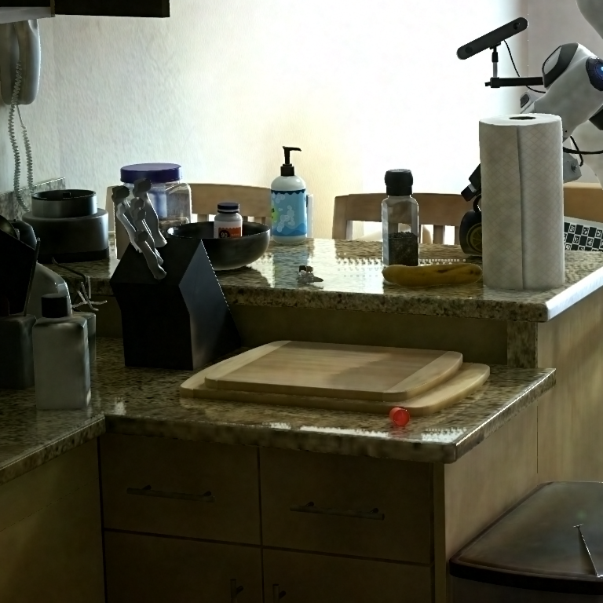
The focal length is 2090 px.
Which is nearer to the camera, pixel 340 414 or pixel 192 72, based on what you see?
pixel 340 414

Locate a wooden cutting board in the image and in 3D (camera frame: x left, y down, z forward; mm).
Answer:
(253, 375), at (75, 117, 3302)

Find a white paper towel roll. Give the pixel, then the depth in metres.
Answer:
(533, 217), 3.477 metres

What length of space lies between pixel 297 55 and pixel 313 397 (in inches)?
89.41

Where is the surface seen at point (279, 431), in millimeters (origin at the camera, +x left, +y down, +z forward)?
(33, 193, 3099)

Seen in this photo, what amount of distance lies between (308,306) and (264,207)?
0.729m

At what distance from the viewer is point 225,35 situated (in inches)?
195.47

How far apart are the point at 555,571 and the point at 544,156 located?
0.777 m

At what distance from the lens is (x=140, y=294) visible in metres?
3.463

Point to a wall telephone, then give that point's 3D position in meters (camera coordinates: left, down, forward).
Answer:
(10, 53), at (0.565, -0.481, 4.047)

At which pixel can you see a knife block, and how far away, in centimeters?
(187, 306), 345.2 centimeters

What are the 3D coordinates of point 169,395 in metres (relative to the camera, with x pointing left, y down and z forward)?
(0.210, 0.150, 3.326)

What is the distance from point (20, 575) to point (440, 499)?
63.2 centimetres

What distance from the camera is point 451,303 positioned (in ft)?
11.324

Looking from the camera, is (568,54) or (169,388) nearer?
(169,388)

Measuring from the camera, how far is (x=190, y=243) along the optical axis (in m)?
3.485

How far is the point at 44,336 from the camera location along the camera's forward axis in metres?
3.236

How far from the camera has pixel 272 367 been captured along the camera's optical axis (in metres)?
3.352

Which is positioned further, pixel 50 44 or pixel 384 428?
pixel 50 44

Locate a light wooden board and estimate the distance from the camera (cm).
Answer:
(423, 407), 314.3 cm

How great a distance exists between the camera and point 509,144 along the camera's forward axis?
3450mm

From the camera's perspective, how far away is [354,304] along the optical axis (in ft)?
11.563

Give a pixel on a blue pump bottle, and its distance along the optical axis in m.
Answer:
(288, 217), 4.002 m
